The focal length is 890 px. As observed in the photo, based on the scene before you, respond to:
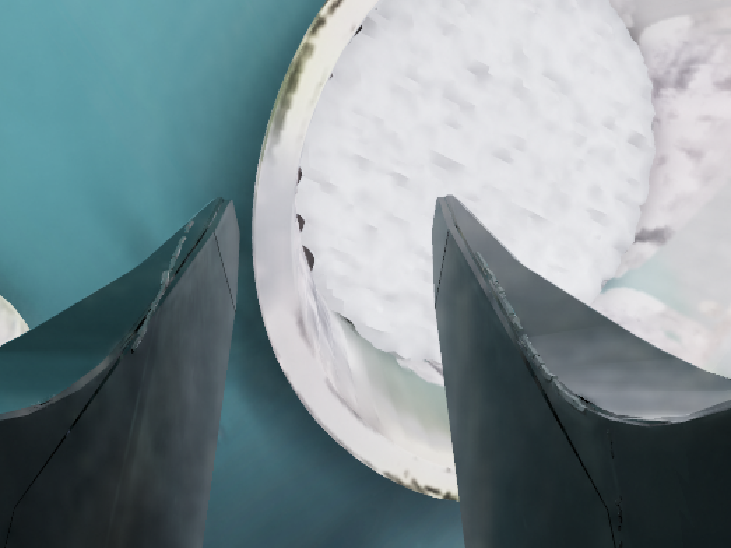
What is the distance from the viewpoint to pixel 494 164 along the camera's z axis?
0.209 metres

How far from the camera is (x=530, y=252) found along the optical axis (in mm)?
222

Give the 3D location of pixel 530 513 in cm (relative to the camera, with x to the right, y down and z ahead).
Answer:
(1.5, 2.2, 8.6)

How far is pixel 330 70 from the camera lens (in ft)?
0.502

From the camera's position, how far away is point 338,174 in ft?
0.632

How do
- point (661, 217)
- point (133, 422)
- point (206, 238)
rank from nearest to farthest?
point (133, 422), point (206, 238), point (661, 217)

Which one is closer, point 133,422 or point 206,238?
point 133,422

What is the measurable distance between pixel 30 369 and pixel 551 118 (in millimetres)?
156

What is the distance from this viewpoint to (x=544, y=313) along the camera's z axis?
0.310ft

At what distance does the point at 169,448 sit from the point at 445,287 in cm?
4.8

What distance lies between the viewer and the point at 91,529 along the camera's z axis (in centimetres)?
8.0

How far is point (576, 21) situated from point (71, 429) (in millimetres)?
169

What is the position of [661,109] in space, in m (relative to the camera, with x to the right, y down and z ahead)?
(0.075, -0.042, 0.225)

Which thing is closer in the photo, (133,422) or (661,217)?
(133,422)

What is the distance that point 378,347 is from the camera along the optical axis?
215 millimetres

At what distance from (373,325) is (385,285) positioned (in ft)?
0.034

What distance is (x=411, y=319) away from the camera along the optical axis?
214 millimetres

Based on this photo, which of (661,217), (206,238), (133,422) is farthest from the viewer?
(661,217)

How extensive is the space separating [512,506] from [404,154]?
11.5 centimetres

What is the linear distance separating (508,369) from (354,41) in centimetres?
11.1

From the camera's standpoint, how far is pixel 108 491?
0.084 meters

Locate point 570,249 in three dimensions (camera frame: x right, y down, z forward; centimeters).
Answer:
(5.1, -0.7, 22.5)
